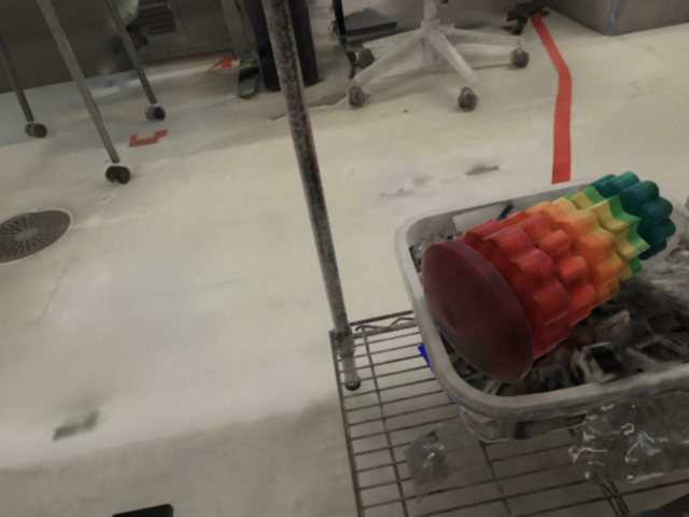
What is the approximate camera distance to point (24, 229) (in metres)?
1.286

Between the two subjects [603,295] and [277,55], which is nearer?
[277,55]

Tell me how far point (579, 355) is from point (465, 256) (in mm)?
156

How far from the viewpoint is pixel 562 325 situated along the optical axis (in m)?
0.429

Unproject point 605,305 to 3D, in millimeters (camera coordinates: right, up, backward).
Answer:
(299, -54, -541)

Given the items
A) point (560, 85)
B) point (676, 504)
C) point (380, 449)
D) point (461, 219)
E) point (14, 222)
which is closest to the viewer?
point (676, 504)

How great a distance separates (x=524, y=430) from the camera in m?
0.493

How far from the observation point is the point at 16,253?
1202mm

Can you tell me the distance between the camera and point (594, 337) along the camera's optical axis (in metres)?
0.500

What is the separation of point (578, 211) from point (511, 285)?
0.107 meters

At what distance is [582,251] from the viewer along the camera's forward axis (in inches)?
17.65

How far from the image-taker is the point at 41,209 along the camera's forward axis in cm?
136.1

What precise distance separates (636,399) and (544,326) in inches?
4.20

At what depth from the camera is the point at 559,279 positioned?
16.87 inches

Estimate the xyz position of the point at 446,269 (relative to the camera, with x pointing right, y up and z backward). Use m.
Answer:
(0.095, -0.011, -0.438)

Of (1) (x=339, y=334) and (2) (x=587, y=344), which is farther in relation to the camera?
(1) (x=339, y=334)

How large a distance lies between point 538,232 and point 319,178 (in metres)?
0.234

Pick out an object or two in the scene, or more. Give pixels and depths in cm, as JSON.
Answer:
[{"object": "rainbow coloured toy", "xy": [466, 299], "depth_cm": 42.2}, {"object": "clear bag", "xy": [457, 442], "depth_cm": 51.3}]
